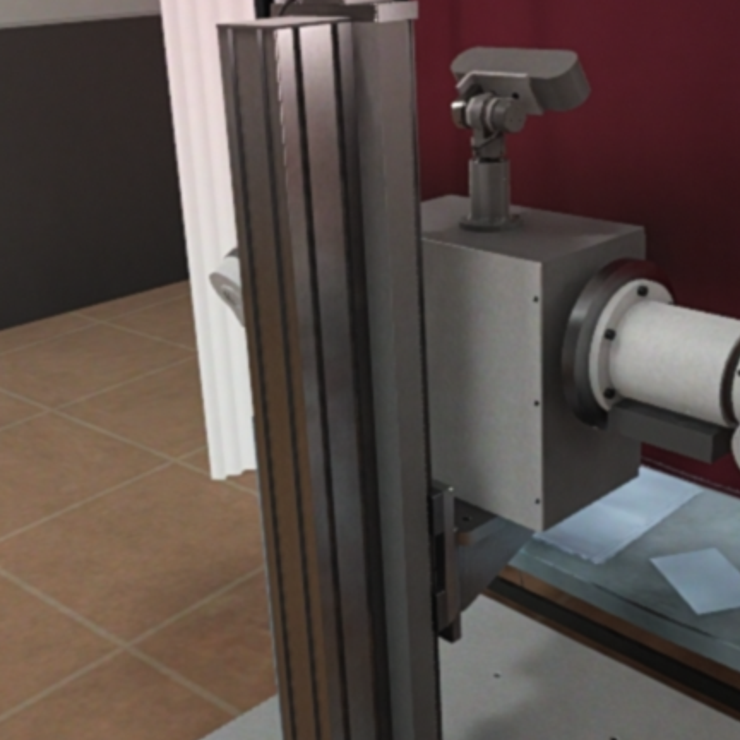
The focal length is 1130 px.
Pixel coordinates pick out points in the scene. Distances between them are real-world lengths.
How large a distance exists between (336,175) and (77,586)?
182.7 cm

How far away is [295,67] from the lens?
900 mm

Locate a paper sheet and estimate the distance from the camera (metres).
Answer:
(704, 572), 1.629 metres

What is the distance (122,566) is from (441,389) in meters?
1.646

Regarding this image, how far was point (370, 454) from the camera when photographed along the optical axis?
3.440ft

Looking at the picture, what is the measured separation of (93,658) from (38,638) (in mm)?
154

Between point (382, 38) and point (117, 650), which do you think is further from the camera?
point (117, 650)

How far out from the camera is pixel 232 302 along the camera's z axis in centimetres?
143.0

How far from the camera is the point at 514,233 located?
3.639 ft

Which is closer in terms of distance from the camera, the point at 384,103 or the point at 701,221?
the point at 384,103

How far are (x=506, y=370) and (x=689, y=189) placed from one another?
3.571 feet

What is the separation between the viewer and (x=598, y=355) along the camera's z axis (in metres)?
1.013

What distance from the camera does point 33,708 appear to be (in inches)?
84.64

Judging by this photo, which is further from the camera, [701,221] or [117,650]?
[117,650]

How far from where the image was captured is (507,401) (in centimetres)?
108.4

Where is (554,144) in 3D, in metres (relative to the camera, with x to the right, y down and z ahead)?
(0.360, -0.440, 2.170)

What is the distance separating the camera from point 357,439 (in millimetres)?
1047

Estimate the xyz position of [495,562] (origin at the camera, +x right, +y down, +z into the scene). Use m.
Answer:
(0.131, 0.200, 1.178)
